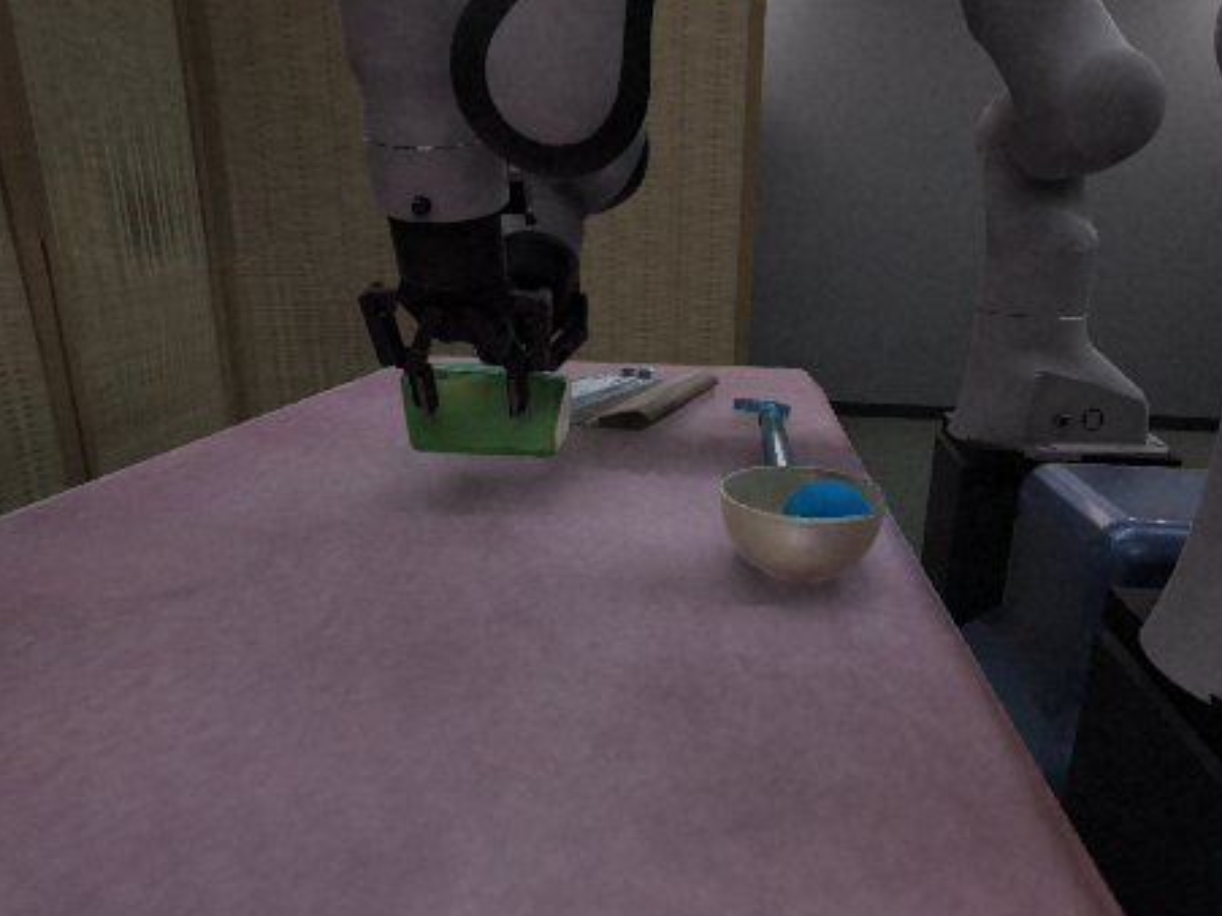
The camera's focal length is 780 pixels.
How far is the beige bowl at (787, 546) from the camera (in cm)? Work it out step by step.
Physical size ≈ 10.3 cm
Opposite edges: (724, 524), (880, 524)
Size in the image = 880 - 724 = 156 px
Distance = focal length · physical size / size in the image = 780 · 10.3 / 156 = 51.5 cm
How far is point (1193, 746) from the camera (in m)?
0.38
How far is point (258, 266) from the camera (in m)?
1.47
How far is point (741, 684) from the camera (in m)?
0.41
